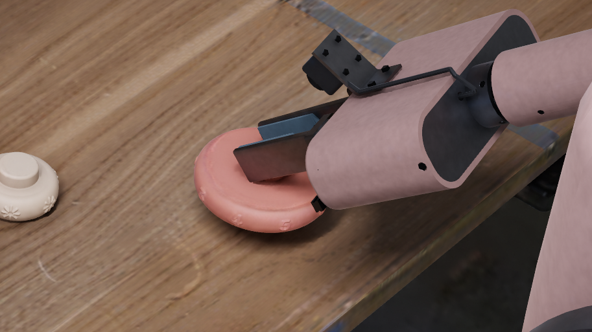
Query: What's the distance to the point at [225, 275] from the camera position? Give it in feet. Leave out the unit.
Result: 5.2
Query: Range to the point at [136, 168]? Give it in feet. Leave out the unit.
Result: 5.4
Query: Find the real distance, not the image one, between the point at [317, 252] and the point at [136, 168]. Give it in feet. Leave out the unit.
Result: 0.4
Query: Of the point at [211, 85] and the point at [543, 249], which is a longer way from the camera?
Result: point at [211, 85]
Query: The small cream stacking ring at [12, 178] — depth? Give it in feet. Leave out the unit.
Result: 5.2
